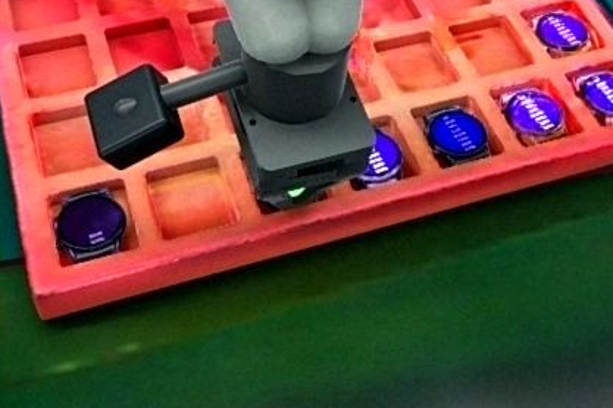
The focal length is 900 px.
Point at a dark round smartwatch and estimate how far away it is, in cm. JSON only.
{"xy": [75, 229], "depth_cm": 53.9}
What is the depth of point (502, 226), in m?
0.598
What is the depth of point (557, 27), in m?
0.685
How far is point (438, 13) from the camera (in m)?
0.685
